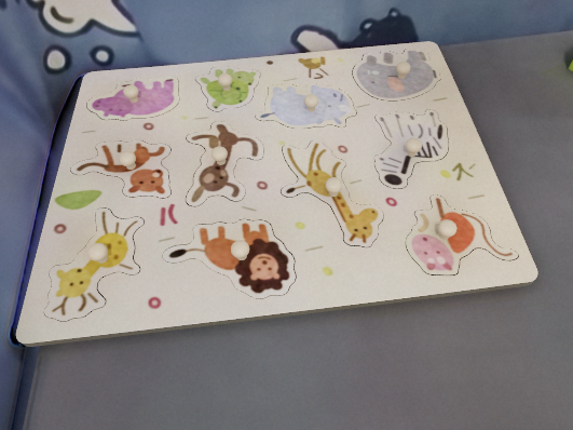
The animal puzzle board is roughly 29cm across.
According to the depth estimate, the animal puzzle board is 27cm from the camera.
